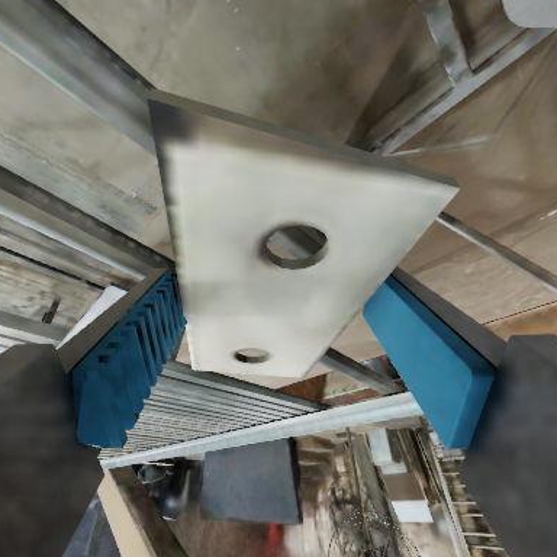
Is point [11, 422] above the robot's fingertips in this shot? No.
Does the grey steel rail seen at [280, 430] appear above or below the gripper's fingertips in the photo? Below.
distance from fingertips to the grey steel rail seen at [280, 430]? 369 mm.
